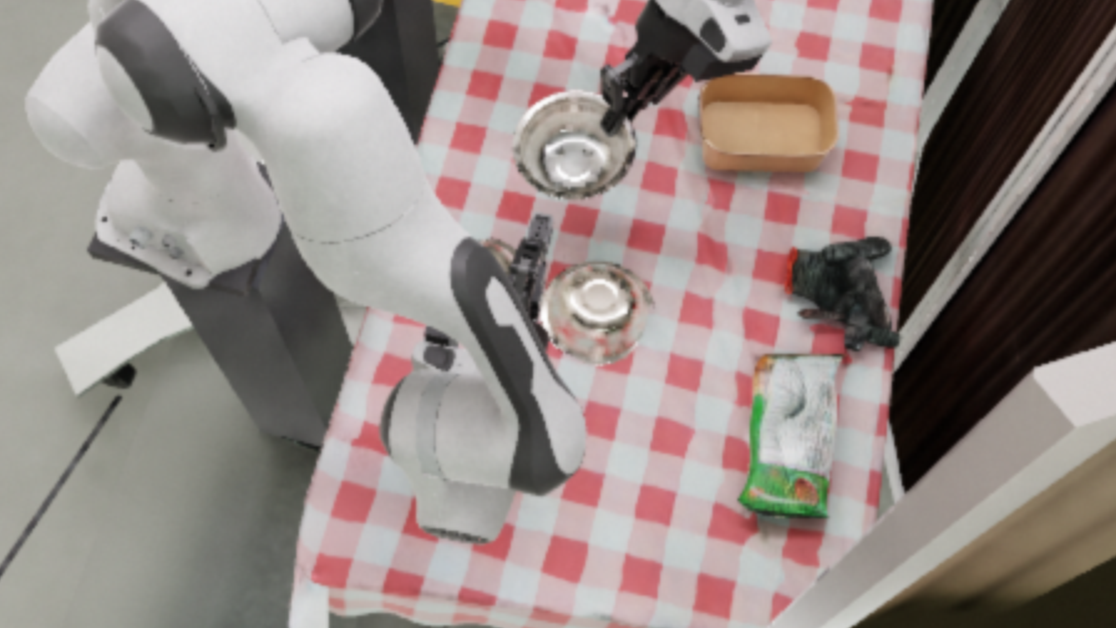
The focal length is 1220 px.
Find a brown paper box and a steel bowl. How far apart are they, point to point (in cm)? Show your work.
Brown paper box: pixel (775, 128), depth ≈ 151.0 cm
Steel bowl: pixel (566, 155), depth ≈ 136.0 cm
Difference in the image plane ≈ 27.6 cm
Depth difference = 151.0 - 136.0 = 15.0 cm
Total distance = √(difference in the image plane² + depth difference²) = √(27.6² + 15.0²) = 31.4 cm
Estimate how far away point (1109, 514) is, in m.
0.656
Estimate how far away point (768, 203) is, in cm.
147.9
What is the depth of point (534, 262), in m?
1.183
